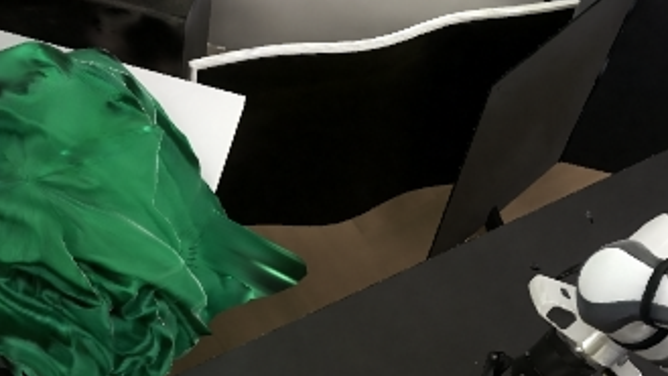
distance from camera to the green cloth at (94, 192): 6 feet.
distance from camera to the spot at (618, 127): 9 feet.
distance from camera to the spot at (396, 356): 6 feet.
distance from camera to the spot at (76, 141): 6 feet.
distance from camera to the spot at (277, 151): 9 feet.
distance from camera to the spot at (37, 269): 6 feet.
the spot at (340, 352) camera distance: 6 feet.
